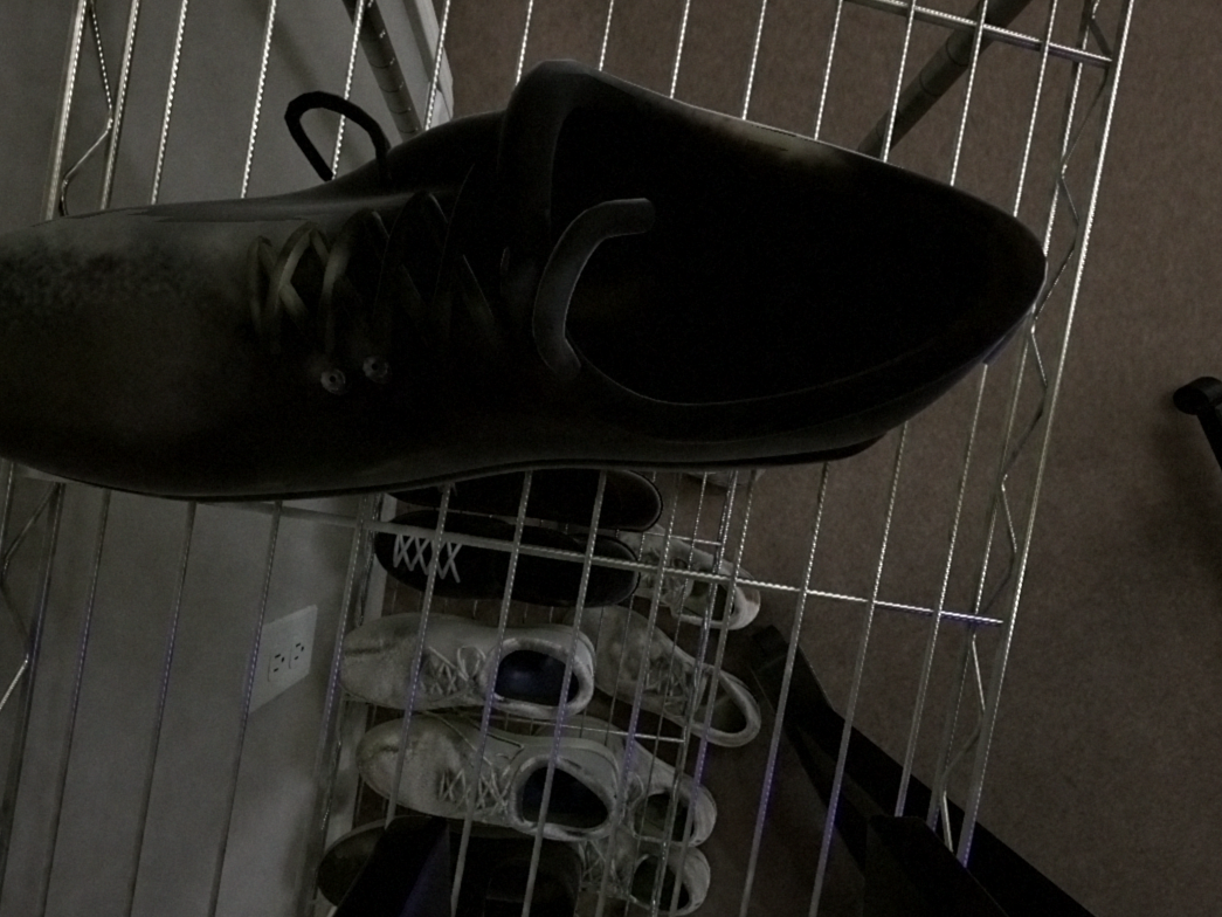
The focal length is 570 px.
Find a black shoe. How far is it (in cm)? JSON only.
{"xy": [50, 343], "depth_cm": 14.3}
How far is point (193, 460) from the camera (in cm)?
15.9
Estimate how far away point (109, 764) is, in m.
0.336
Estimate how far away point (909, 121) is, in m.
0.391
